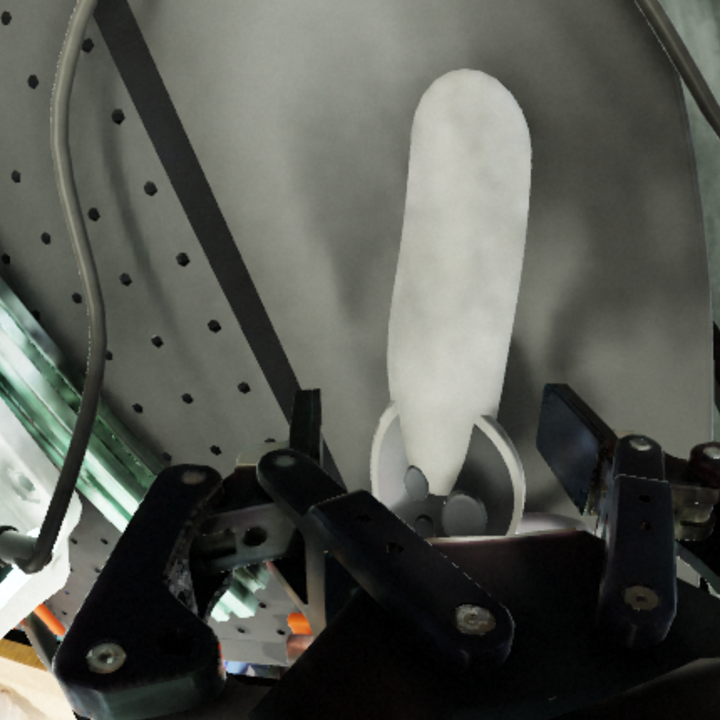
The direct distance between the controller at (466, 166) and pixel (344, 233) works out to 6.4 centimetres.
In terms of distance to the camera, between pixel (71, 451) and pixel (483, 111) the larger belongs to pixel (71, 451).
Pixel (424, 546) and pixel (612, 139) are 12.6 centimetres apart.
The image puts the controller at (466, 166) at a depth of 12.3 centimetres.
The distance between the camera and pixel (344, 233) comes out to 18.1 centimetres.
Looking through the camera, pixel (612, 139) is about 14.9 centimetres away.
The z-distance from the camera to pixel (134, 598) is 7.8 centimetres.
